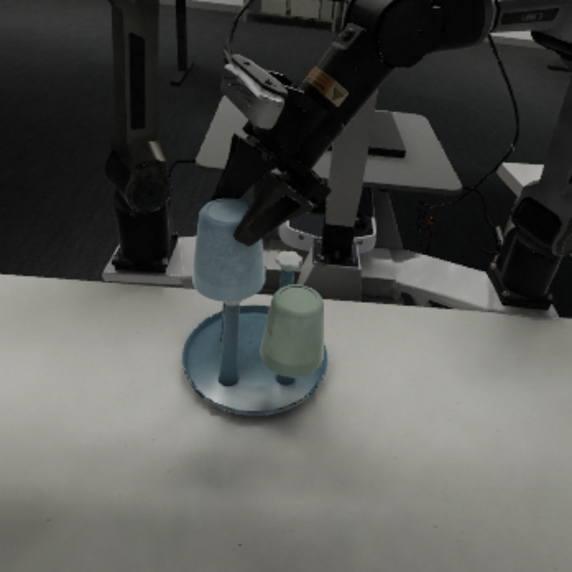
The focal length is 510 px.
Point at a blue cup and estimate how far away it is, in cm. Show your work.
Location: (214, 275)
Edge pixels: (228, 198), (228, 302)
Span in pixels = 302 - 198 = 104 px
Real span ~ 10.1 cm
Depth = focal length * real span / span in pixels = 510 * 10.1 / 104 = 49.5 cm
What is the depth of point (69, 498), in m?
0.487
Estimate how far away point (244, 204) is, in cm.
50.2
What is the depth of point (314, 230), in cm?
92.7
